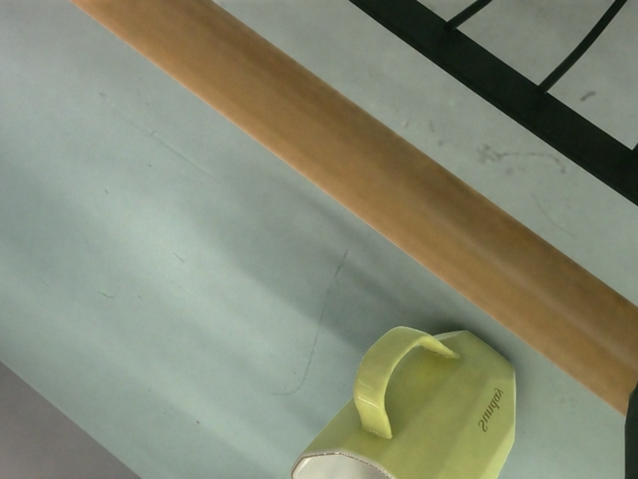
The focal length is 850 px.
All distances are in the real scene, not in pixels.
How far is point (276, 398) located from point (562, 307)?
444 mm

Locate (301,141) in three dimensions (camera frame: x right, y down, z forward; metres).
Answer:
(-0.003, -0.020, 0.171)

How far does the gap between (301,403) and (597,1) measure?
33.9 cm

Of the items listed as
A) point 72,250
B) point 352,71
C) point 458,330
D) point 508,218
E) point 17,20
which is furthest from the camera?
point 72,250

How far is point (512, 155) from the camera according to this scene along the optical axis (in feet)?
1.255

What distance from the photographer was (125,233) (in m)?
0.584

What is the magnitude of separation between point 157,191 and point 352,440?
0.769ft

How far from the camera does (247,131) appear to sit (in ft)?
0.587

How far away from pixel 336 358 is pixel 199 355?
129 millimetres

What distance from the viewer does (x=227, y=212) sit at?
20.23 inches

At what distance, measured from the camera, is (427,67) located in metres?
0.384

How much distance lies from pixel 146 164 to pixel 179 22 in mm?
365

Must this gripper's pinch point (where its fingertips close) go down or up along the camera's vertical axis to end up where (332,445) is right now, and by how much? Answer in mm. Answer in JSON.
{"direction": "down", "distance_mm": 77}

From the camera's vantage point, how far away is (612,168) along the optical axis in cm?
18.8

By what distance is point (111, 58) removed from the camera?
501mm

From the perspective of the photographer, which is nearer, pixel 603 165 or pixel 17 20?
pixel 603 165

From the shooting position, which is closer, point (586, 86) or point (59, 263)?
point (586, 86)

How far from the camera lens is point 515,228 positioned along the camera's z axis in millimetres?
164

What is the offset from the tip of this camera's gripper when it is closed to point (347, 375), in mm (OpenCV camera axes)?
(19, 70, 430)

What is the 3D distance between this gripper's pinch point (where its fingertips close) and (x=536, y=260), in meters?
0.075

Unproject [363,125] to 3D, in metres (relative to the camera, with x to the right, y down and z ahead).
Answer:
(0.009, -0.023, 0.170)

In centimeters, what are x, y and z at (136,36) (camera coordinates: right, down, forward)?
(-3.9, -4.3, 18.2)

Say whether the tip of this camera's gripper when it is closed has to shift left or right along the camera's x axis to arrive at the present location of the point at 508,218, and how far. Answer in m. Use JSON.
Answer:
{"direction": "right", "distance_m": 0.038}

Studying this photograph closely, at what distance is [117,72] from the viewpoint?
19.84 inches

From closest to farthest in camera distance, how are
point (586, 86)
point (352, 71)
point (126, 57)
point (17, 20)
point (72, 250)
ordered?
point (586, 86) < point (352, 71) < point (126, 57) < point (17, 20) < point (72, 250)

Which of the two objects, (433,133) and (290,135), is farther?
(433,133)

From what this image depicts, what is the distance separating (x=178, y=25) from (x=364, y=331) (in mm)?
342
